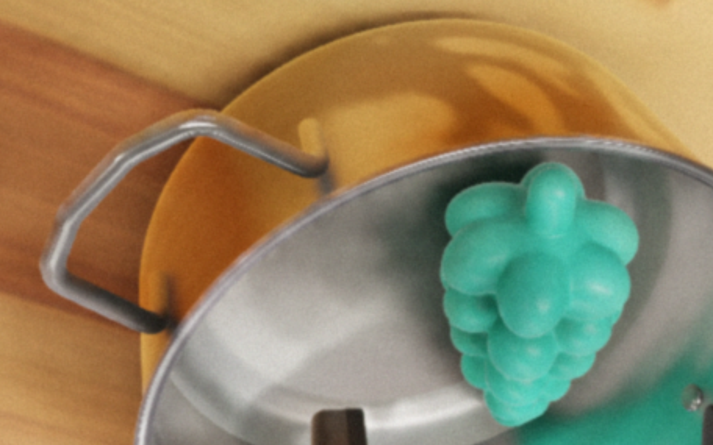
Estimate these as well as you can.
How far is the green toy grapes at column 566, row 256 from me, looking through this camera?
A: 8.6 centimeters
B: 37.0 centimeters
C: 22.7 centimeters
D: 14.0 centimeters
C
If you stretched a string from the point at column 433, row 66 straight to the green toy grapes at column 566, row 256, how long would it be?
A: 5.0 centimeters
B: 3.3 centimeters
A
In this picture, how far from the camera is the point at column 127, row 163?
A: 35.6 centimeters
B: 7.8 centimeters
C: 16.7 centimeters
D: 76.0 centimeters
C
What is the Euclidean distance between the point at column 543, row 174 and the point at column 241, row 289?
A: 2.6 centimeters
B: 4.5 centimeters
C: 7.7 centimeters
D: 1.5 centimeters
C
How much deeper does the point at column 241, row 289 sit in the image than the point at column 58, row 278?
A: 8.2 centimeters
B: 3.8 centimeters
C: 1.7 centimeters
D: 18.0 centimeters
A
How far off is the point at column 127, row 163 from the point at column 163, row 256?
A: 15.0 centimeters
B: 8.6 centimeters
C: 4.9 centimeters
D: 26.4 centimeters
C
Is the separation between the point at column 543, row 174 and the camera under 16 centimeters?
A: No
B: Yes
A
